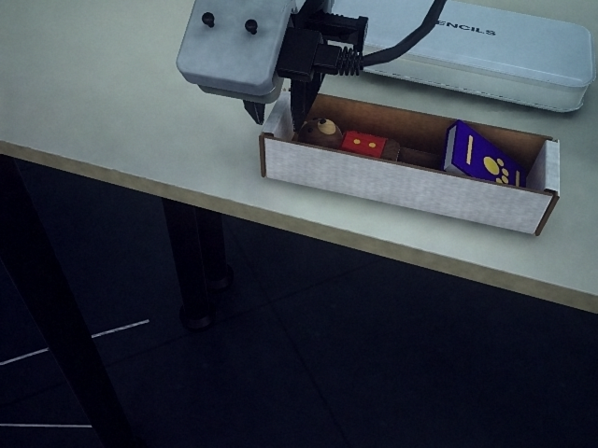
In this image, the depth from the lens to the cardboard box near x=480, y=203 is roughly 36 centimetres.
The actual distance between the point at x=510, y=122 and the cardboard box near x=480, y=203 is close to 11 centimetres.
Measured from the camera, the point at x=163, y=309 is 126 centimetres away.
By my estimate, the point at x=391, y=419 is 111 centimetres from the camera.
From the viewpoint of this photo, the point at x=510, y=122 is 45 centimetres away.
